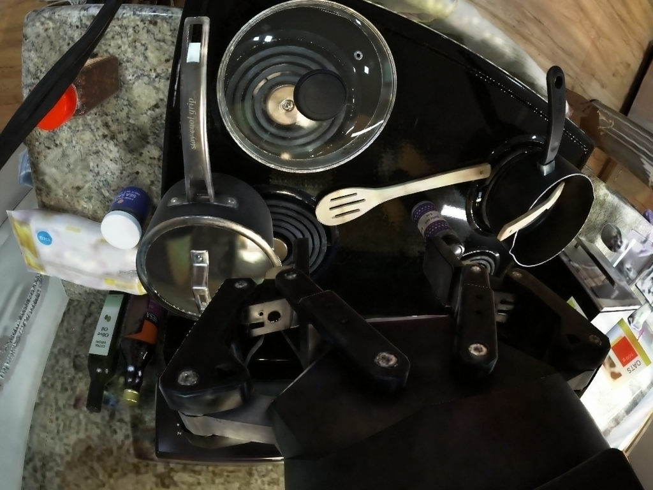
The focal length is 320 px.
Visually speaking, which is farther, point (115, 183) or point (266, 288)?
point (115, 183)

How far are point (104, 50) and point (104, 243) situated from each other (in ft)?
0.995

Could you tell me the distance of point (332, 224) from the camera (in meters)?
0.487

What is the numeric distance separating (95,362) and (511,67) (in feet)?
3.025

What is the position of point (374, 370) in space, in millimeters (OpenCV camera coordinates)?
(11, 29, 69)

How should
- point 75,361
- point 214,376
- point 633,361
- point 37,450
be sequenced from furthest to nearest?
point 633,361, point 75,361, point 37,450, point 214,376

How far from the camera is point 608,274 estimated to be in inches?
21.76

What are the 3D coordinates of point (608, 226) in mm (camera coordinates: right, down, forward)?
(922, -60, 745)

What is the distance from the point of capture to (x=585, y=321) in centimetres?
8.4

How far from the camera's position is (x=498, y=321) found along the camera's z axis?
122mm

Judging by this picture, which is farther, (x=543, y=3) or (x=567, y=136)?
(x=543, y=3)

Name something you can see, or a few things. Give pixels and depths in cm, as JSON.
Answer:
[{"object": "dark bottle", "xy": [142, 353], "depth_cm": 46.8}, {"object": "slotted wooden spatula", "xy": [391, 192], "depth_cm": 47.1}, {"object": "clear glass lid", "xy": [301, 116], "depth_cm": 31.7}]

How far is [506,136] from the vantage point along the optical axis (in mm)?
443

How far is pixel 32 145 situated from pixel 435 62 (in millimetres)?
629

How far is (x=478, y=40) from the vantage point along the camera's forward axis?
398mm

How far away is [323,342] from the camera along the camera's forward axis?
0.335ft

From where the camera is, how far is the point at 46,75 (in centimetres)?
6.4

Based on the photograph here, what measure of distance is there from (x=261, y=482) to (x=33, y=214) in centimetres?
62.4
